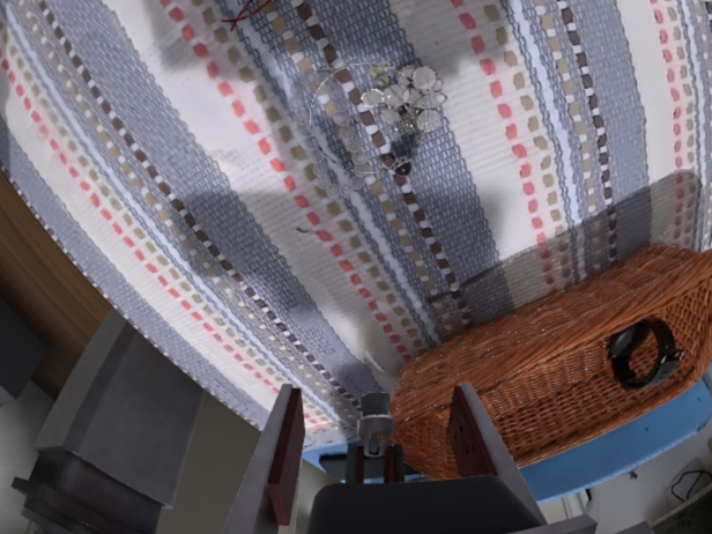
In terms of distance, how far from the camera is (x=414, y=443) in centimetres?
26.1

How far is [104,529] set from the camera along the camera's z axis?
19.9 cm

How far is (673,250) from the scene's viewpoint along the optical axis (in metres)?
0.182

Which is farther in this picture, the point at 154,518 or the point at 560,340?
the point at 154,518

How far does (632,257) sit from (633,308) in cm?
8.0

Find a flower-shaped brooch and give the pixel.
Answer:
[392, 97]

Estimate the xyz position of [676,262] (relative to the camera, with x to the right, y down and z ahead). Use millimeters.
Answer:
(216, -3, 171)

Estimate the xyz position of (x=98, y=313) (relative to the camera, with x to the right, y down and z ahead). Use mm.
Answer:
(-1199, 215, 1353)

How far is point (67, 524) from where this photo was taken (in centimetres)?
18.1

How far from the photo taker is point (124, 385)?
0.304m

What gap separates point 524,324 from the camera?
228mm

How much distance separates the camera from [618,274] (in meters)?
0.208

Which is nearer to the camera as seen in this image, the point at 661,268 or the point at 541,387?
the point at 661,268

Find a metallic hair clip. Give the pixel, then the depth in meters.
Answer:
(372,416), 0.110 meters

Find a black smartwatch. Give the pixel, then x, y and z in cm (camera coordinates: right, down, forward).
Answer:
[638,331], at (24.3, 5.4, 23.6)

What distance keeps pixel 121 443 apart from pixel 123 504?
64mm

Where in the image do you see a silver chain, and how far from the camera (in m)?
(400,163), 0.172 m

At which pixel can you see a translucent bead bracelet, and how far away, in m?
[355, 184], 0.188 m

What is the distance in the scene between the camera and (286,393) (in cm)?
11.0

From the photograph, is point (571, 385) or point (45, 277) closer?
point (571, 385)

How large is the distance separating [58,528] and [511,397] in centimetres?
44.6

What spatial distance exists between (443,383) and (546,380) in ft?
0.488
